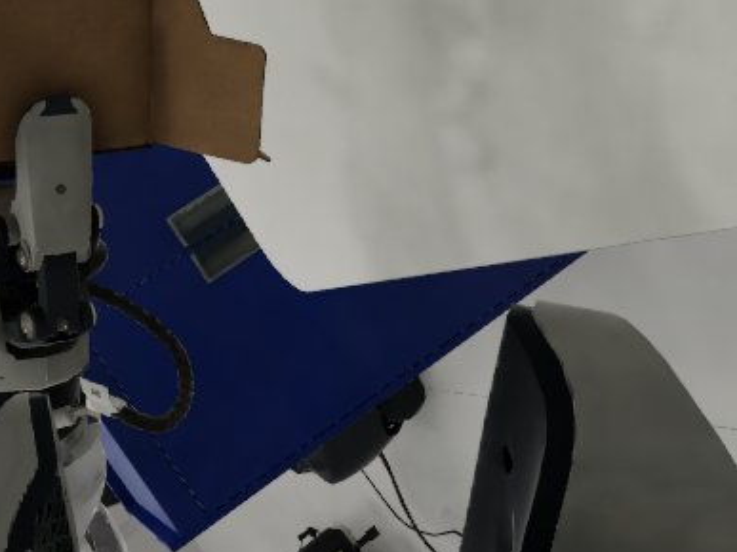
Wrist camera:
> teleop check: sideways distance from claw to pixel (69, 313)? A rough figure will do. Spell it out.
Seven centimetres to the left.
> What is the separation between the fingertips and pixel (549, 12)? A rough figure will do. Spell it out.
Thirty centimetres.
